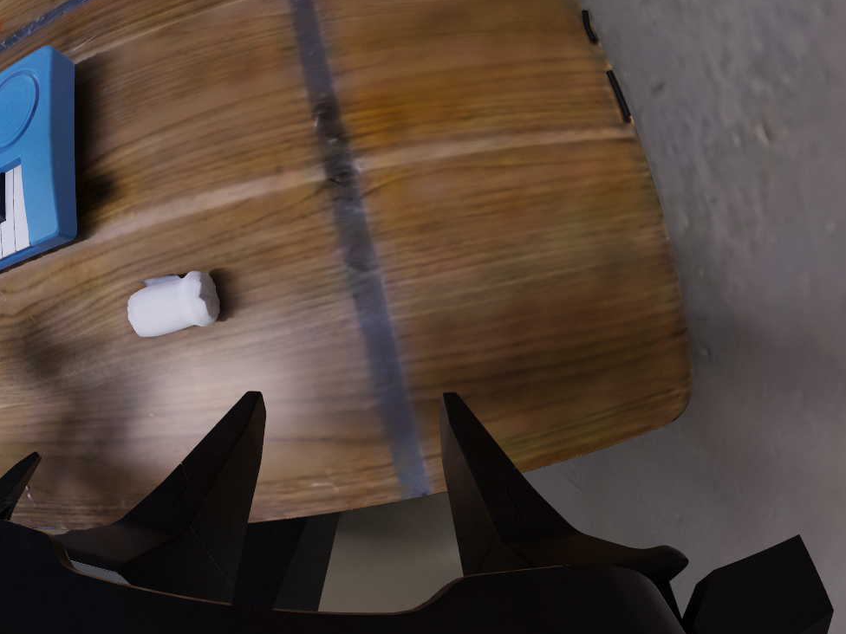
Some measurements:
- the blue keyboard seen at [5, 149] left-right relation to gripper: left
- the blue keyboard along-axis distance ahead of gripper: 17.8 cm
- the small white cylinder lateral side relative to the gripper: left
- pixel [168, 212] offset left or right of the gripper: left by 13.5 cm
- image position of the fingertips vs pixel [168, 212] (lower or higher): lower
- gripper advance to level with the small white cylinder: 11.9 cm
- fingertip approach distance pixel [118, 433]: 8.8 cm
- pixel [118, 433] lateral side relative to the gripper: left
